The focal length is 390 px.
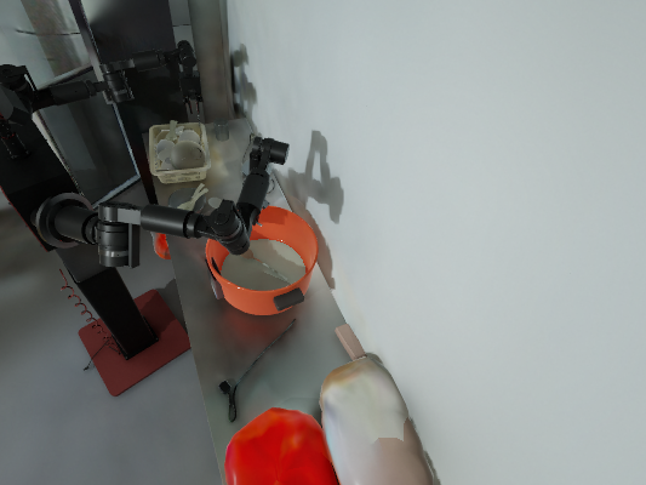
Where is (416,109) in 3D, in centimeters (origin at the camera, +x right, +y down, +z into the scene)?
(19.8, -28.1, 83.7)

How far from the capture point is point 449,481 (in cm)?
111.4

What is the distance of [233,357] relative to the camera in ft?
4.726

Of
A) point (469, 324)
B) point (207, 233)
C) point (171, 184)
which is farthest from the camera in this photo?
point (171, 184)

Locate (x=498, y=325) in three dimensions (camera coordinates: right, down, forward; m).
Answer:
(0.340, 0.161, 0.768)

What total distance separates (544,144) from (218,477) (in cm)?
197.9

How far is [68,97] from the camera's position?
151.1 cm

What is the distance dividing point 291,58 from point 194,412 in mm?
1753

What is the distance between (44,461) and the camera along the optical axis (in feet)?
5.964

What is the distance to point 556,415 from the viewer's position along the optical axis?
0.689 m

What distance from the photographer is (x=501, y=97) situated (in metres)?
0.632

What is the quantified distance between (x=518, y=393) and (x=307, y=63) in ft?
3.684

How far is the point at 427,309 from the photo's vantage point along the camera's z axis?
995 mm

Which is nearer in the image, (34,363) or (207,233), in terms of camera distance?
(207,233)

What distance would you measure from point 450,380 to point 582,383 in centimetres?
38.2

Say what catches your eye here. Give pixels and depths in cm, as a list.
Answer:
- orange round container [299,251]: 170.9 cm
- cream draining basket [153,130]: 202.3 cm
- power cord [223,388]: 134.8 cm

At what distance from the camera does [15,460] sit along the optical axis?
5.928ft

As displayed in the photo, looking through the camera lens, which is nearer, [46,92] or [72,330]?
[46,92]
